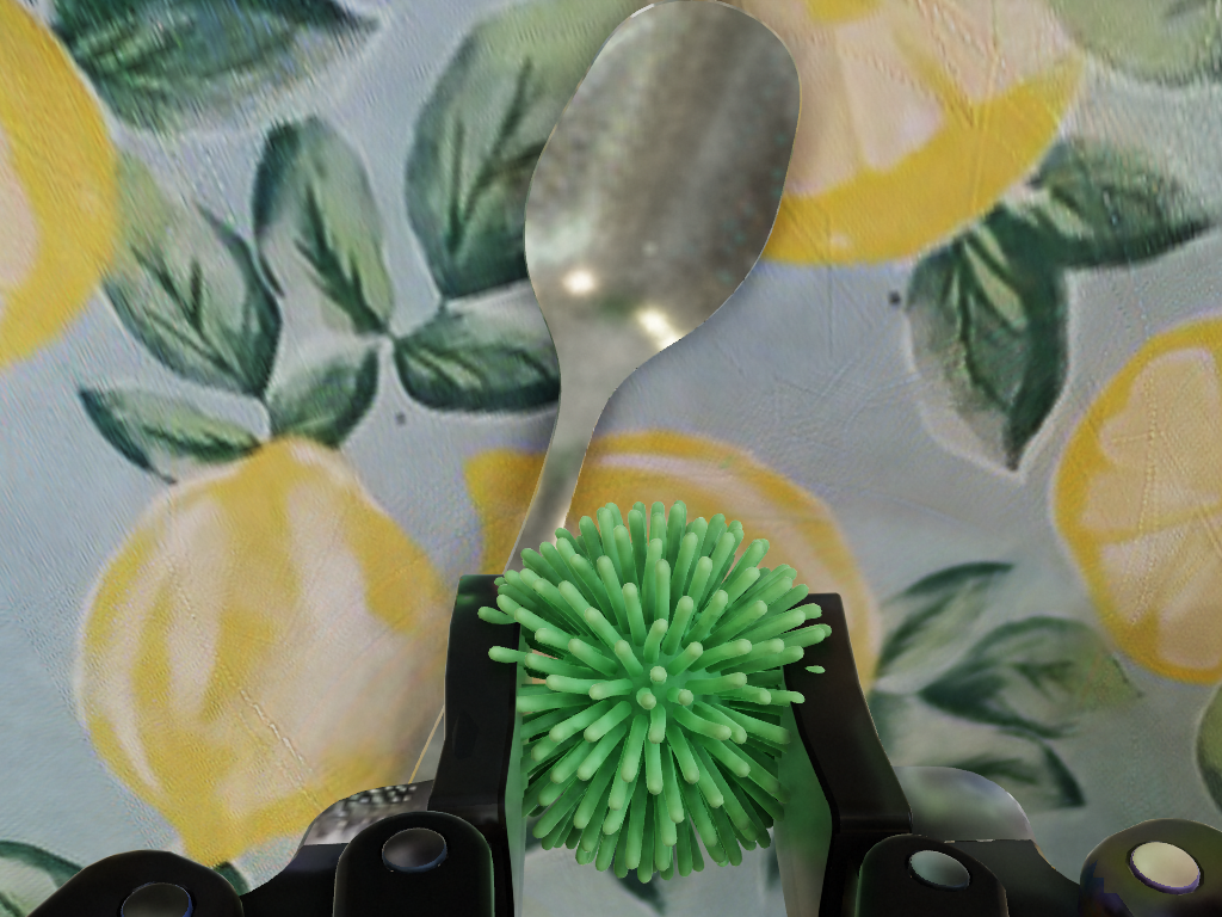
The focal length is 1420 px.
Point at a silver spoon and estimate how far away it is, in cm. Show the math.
Position in the image: (622, 248)
Opposite edges: (522, 241), (696, 328)
Span in the image = sqrt((696 - 522)^2 + (328 - 241)^2) = 195 px
Real span ≈ 3.2 cm
Distance from the camera = focal length * real span / span in the image = 1420 * 3.2 / 195 = 23.3 cm
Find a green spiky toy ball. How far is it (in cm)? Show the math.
Position in the image: (683, 641)
Opposite edges: (630, 510), (701, 840)
Span in the image = sqrt((701 - 630)^2 + (840 - 510)^2) = 338 px
Real span ≈ 3.2 cm
Distance from the camera = focal length * real span / span in the image = 1420 * 3.2 / 338 = 13.4 cm
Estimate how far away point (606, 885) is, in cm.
28.8
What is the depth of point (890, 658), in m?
0.26
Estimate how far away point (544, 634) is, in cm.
13.1
